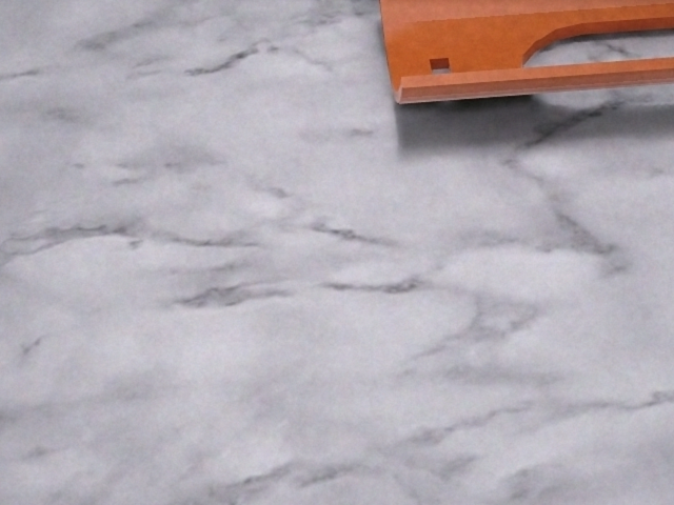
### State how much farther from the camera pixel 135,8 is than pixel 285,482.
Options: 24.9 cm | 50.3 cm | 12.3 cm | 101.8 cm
24.9 cm

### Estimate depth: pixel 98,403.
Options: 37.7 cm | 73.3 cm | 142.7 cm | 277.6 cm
73.3 cm

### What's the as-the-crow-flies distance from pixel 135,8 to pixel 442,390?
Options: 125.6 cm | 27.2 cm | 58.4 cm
27.2 cm

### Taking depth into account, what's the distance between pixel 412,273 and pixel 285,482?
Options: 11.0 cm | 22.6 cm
11.0 cm

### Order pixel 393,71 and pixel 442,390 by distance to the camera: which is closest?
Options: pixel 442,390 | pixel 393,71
pixel 442,390

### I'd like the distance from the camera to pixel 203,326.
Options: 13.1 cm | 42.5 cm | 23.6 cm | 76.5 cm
76.5 cm

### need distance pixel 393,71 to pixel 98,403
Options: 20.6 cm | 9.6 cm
20.6 cm

